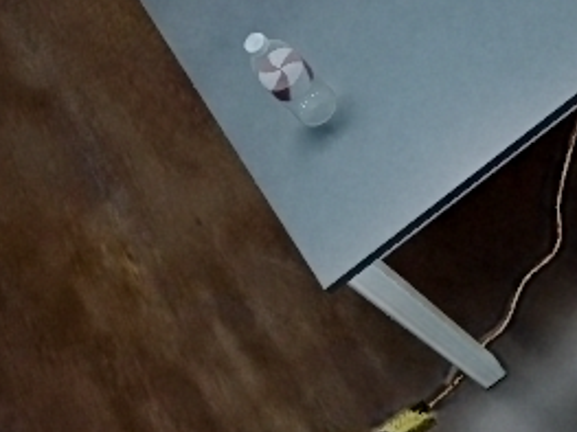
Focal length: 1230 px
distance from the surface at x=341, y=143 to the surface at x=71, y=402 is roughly 1.3 m
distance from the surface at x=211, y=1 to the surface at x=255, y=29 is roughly 0.1 m
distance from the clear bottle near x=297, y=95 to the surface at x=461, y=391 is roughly 0.9 m
